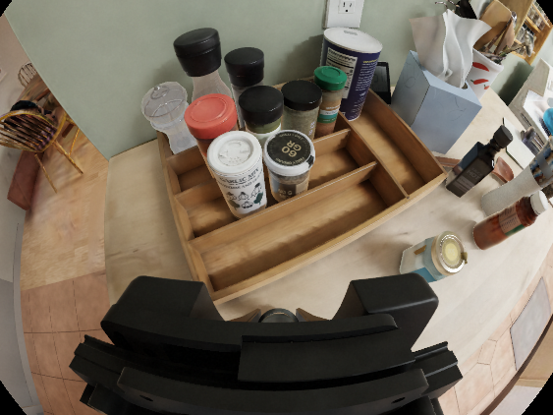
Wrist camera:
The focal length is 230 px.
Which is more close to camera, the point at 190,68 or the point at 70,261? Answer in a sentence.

The point at 190,68 sits closer.

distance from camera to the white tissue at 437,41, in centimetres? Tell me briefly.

Estimated at 19.8 cm.

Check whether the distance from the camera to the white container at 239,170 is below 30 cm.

Yes.

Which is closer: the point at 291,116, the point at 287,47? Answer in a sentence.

The point at 291,116 is nearer.

